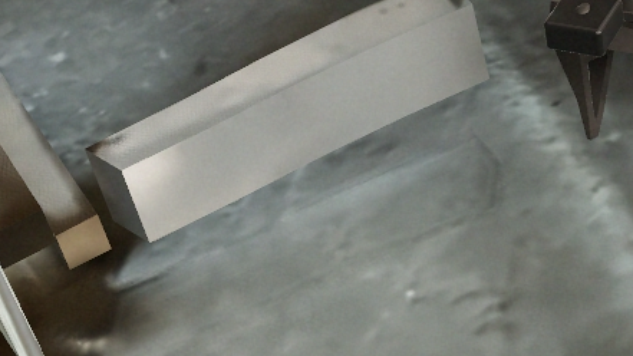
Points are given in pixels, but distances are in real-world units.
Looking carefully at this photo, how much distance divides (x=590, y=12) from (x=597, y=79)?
0.430 ft

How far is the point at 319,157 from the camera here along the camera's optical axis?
2.015 m

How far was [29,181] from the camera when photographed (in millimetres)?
2094

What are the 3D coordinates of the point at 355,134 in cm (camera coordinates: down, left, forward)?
(-3.7, -3.3, 201.5)

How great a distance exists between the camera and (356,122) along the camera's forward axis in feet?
6.588

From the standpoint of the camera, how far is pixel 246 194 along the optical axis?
200.6 centimetres

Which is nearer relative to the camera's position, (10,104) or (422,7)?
(422,7)

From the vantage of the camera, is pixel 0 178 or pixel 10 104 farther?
pixel 10 104

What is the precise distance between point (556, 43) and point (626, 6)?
0.080m

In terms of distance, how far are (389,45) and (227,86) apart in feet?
0.454

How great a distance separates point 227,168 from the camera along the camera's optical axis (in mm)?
1981

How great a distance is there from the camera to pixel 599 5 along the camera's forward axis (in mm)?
1598

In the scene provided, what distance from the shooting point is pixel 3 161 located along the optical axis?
80.64 inches

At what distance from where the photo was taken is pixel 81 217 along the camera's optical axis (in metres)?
2.046

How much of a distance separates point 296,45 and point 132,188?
183 mm

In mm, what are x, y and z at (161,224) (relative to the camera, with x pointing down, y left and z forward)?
(39, 129, 1989)
